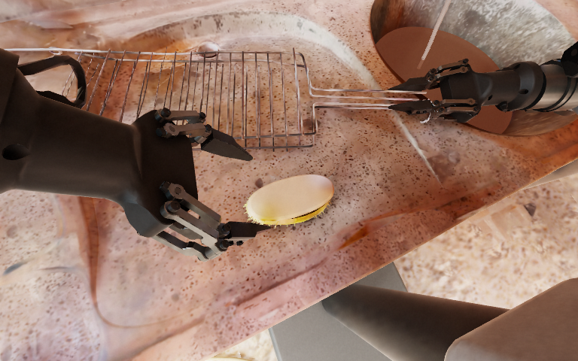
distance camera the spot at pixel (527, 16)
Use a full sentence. By my estimate, the spot at pixel (527, 16) is 54.8 cm from the camera.
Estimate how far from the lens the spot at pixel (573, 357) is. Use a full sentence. Seen from the camera, the spot at pixel (573, 357) lies at a depth of 15.4 cm.
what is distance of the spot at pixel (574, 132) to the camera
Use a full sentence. From the lens, the spot at pixel (574, 132) is about 41.2 cm away.
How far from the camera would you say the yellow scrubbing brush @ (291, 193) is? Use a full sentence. The image puts the yellow scrubbing brush @ (291, 193) at a depth of 30.3 cm.
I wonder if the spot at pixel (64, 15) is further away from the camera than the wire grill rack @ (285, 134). Yes.
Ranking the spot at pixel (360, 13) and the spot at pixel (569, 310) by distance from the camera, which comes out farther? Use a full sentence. Between the spot at pixel (569, 310) and the spot at pixel (360, 13), the one that lies farther from the camera is the spot at pixel (360, 13).
